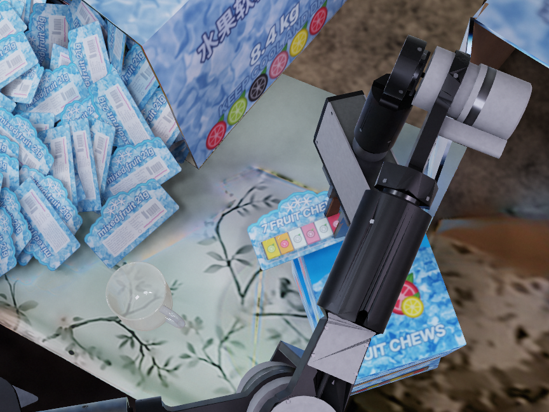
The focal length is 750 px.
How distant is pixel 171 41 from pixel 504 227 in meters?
0.58

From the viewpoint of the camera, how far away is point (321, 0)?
1.26 m

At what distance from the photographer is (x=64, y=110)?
1.18 m

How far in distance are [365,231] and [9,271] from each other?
2.392 feet

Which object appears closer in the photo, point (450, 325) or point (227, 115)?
point (450, 325)

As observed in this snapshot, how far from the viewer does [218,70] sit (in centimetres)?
110.3

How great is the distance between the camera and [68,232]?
1143mm

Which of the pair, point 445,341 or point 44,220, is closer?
point 445,341

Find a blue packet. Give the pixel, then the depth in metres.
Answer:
[297,223], 0.946 metres

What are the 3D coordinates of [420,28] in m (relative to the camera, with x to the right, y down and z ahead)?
(0.257, -0.310, 1.319)

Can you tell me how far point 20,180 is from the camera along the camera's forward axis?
1184 millimetres

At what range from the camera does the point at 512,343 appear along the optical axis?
3.563ft

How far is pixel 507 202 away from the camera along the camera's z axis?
1176 mm

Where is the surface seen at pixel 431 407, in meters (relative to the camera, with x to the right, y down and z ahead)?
(0.220, 0.283, 1.055)

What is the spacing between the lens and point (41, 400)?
1.82m

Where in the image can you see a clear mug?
[147,294]

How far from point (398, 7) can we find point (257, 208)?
18.12 inches

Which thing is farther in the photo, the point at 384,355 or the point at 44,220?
the point at 44,220

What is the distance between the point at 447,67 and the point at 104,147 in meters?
0.66
